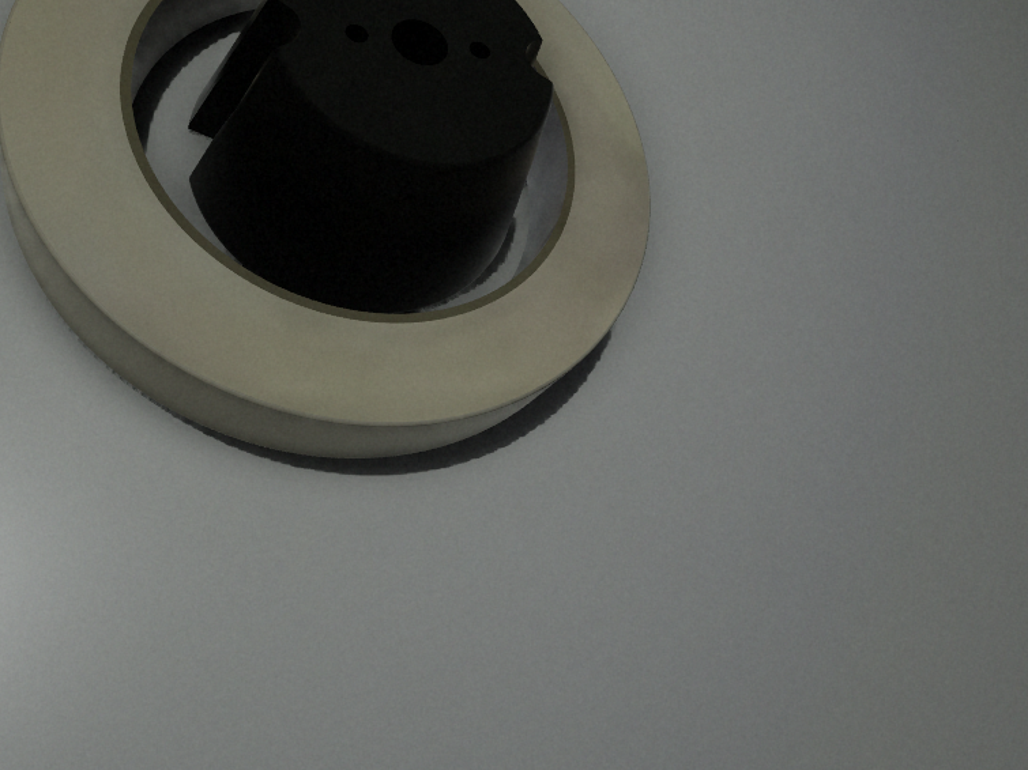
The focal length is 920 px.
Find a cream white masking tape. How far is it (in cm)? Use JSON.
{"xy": [64, 162], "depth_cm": 13.4}
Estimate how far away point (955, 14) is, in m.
0.303
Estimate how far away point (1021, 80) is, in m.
0.302
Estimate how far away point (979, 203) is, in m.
0.260
